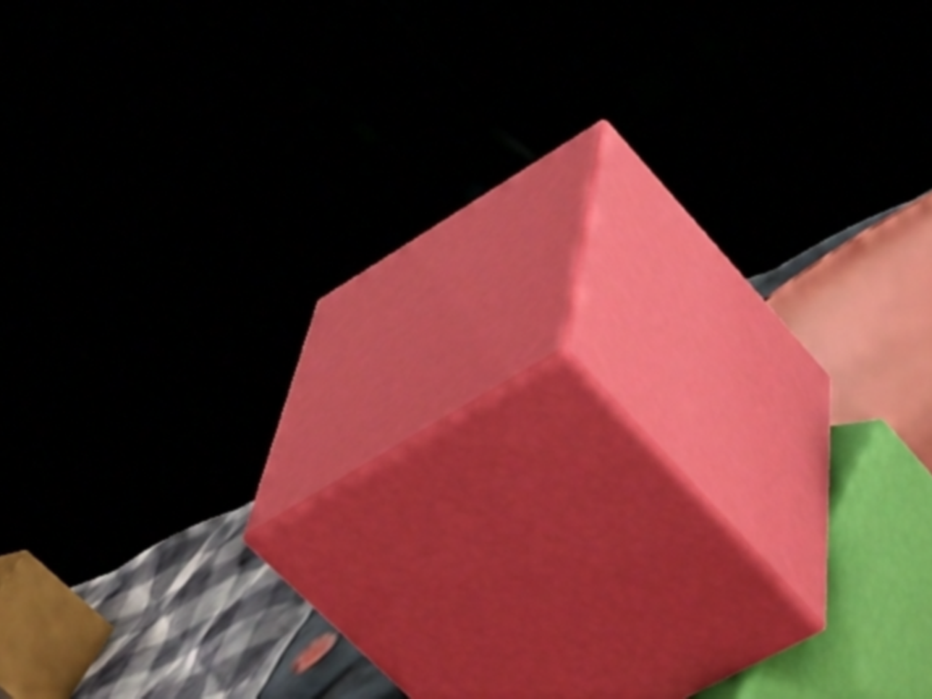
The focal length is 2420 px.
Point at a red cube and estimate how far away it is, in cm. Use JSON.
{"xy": [557, 326], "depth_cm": 26.9}
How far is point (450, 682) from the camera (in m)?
0.296
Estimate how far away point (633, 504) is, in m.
0.275
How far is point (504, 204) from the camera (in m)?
0.305
